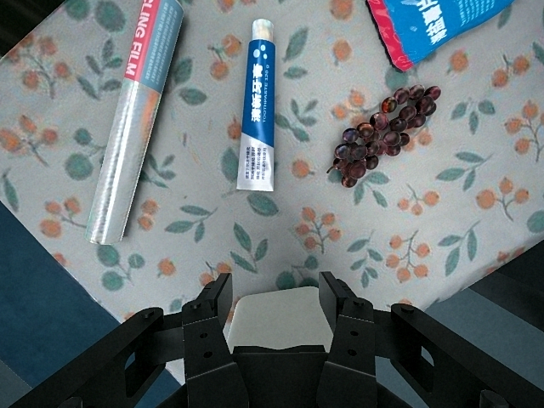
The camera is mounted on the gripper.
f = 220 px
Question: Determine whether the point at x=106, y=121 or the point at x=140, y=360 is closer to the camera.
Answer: point at x=140, y=360

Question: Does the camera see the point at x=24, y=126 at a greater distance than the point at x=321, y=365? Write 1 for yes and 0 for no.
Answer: 1

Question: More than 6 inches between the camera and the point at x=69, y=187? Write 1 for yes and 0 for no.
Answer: 1

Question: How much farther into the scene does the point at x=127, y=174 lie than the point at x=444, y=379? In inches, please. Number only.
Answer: 7.5

